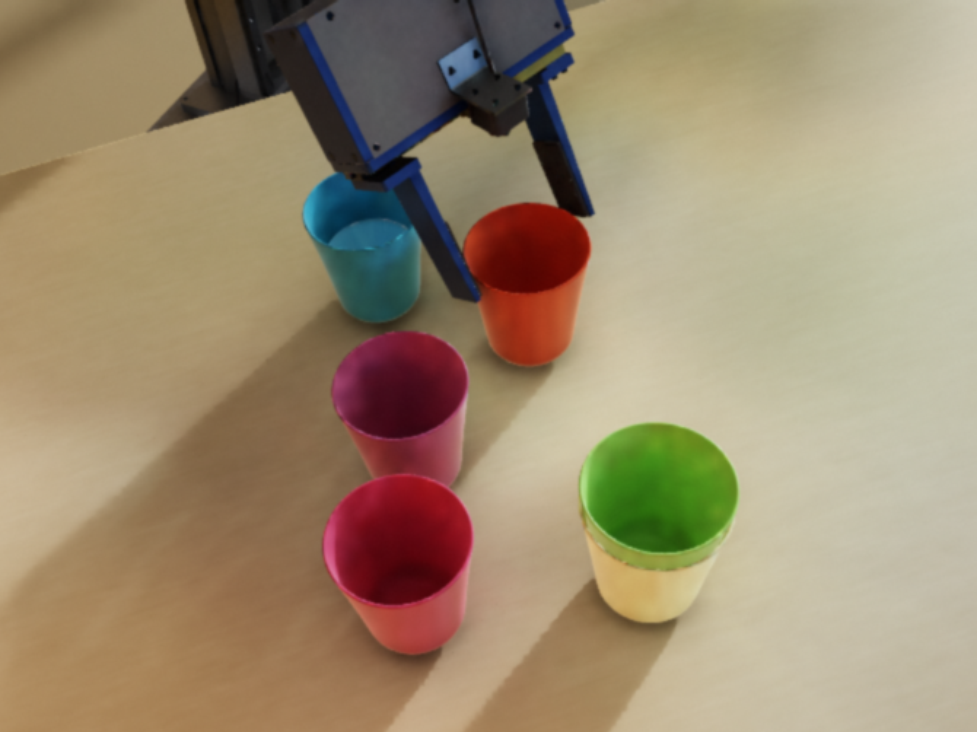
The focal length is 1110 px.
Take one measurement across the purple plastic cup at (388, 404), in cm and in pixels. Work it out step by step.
Actual size ≈ 7.4 cm
Opposite edges: (332, 399), (464, 412)
Size in pixels = sqrt((464 - 332)^2 + (412 - 399)^2) = 133 px
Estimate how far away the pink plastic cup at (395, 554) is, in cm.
61.0
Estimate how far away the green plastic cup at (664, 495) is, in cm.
53.8
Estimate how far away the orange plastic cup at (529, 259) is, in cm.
70.1
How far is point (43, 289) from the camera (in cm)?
81.4
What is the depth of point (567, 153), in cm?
65.6
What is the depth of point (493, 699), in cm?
59.5
